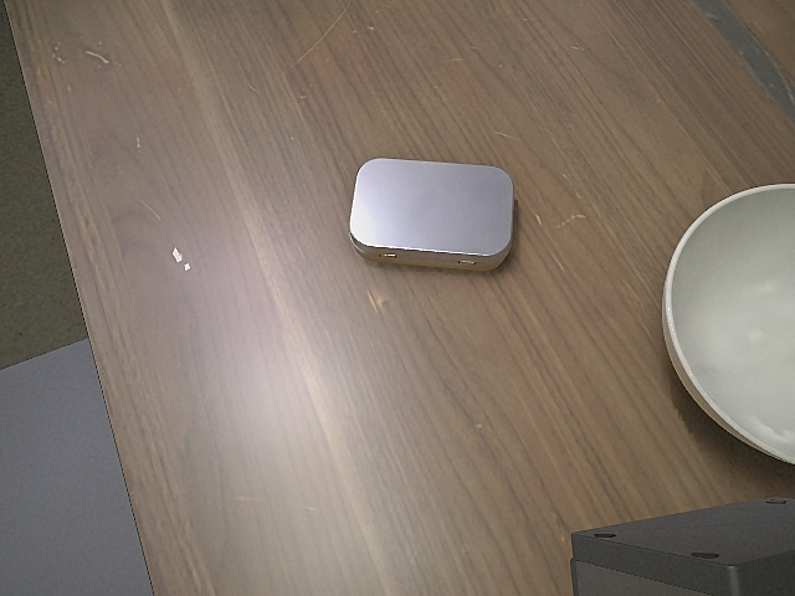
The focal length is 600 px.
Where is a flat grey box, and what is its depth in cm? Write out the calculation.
Pixel: (455, 214)
Opposite edges: (351, 206), (512, 220)
Apparent size = sqrt((512 - 351)**2 + (220 - 206)**2) = 162 px
Real size ~ 9.4 cm
Distance from the camera = focal length * real size / apparent size = 600 * 9.4 / 162 = 34.8 cm
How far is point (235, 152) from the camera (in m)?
0.392
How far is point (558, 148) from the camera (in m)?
0.385
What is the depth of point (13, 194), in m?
1.399
